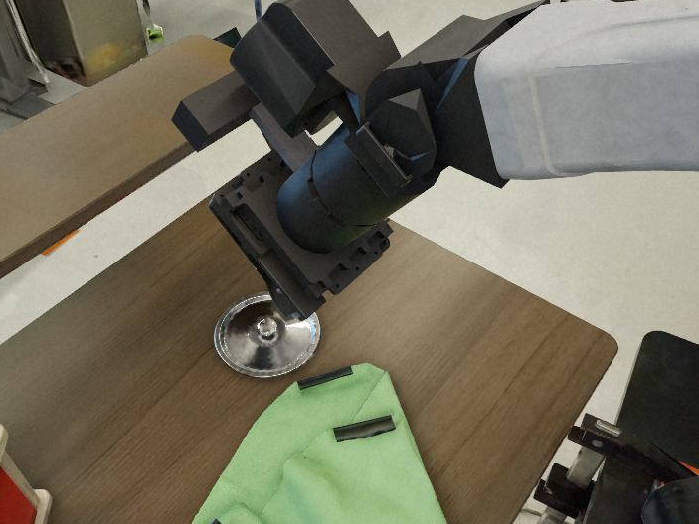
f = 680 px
Operator: How far back from the lens is the spot at (588, 273)?
Options: 101.8 centimetres | 164.0 centimetres | 63.2 centimetres | 39.3 centimetres
Robot: 164.0 centimetres
Operator: How far apart are the spot at (332, 285) and the spot at (588, 273) in real space, point to point?
Options: 195.9 centimetres | 62.0 centimetres | 91.0 centimetres | 133.5 centimetres
Robot: 133.5 centimetres
Operator: Estimate how far from the lens the spot at (452, 417) is.
Options: 57.4 centimetres | 121.7 centimetres
Robot: 57.4 centimetres
